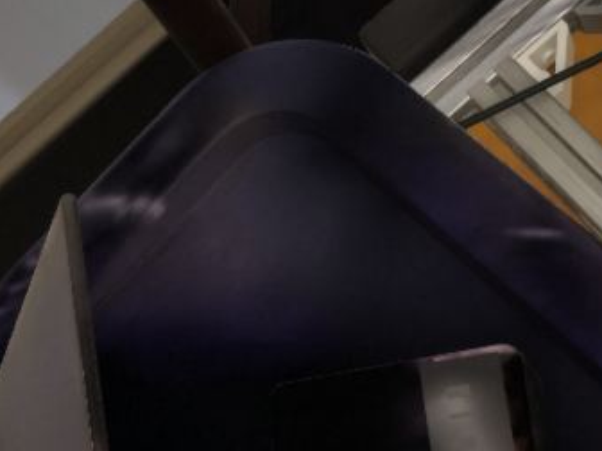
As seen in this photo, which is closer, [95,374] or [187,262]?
[95,374]

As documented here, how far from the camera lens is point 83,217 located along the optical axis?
0.743 metres

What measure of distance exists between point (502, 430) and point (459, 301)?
9.5cm

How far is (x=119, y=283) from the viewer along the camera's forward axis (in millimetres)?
745

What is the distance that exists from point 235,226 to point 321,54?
0.101 m

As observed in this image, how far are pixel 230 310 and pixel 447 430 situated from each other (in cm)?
15.8

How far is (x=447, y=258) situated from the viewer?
0.684 m

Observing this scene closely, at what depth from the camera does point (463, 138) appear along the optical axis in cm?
68.3

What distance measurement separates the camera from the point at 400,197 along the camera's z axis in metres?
0.690

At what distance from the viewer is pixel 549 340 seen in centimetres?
65.0

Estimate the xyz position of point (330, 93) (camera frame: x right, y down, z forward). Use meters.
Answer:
(0.015, -0.068, 0.715)

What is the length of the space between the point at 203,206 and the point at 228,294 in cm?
5.4

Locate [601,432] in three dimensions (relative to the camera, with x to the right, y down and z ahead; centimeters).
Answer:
(13.4, 9.3, 62.8)

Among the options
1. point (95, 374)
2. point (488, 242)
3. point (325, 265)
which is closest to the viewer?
point (95, 374)

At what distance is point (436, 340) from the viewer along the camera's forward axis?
0.671 metres

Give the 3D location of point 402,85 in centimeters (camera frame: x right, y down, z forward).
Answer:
(5.1, -7.1, 70.7)

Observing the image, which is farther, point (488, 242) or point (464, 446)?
point (488, 242)

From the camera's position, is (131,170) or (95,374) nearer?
(95,374)

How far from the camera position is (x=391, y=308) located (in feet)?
2.247

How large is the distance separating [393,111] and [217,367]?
15.7cm

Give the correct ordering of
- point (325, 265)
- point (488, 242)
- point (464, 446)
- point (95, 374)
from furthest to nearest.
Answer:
point (325, 265) > point (488, 242) > point (464, 446) > point (95, 374)

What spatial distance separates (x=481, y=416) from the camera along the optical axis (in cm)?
59.9

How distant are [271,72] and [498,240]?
16.0 cm
